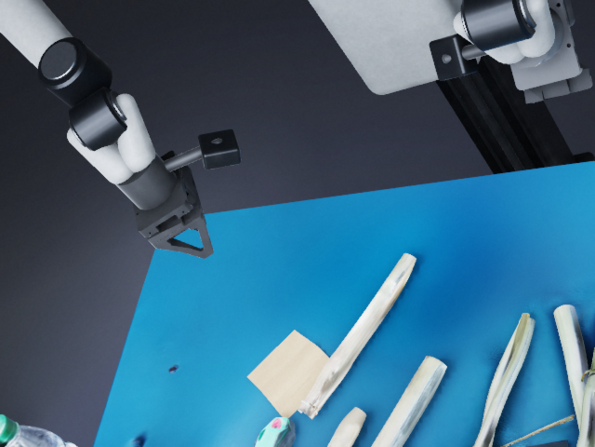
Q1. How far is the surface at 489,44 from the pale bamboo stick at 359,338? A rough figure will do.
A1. About 0.4 m.

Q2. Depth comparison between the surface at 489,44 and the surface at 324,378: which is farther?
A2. The surface at 324,378.

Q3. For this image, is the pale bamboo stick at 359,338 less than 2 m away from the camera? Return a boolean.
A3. True

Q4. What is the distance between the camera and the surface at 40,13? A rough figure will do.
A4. About 1.2 m.

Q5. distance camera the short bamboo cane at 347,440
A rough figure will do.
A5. About 1.2 m.

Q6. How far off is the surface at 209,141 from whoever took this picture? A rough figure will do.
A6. About 1.2 m.

